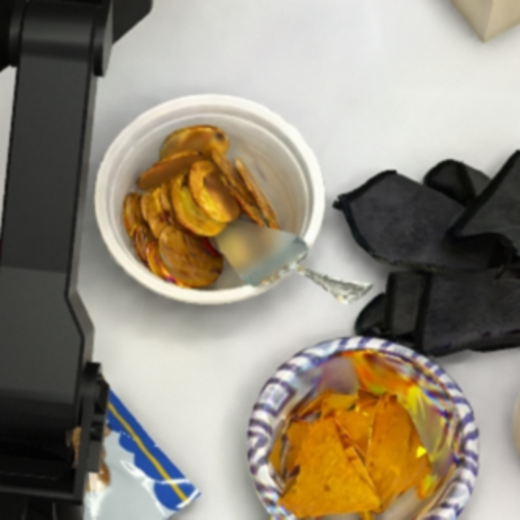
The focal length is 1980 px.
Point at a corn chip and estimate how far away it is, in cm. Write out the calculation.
Position in the image: (316, 492)
Opposite edges: (279, 498), (358, 458)
Apparent size = √((358 - 279)² + (498 - 458)²) = 89 px
Actual size ≈ 5.7 cm
Distance from the camera = focal length × actual size / apparent size = 1980 × 5.7 / 89 = 126.8 cm
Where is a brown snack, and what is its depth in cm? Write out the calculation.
Position in the image: (191, 252)
Opposite edges: (156, 247), (223, 270)
Apparent size = √((223 - 156)² + (270 - 247)²) = 71 px
Actual size ≈ 4.9 cm
Distance from the camera = focal length × actual size / apparent size = 1980 × 4.9 / 71 = 136.6 cm
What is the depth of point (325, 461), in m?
1.26
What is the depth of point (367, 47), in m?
1.45
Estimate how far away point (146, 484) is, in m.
1.28
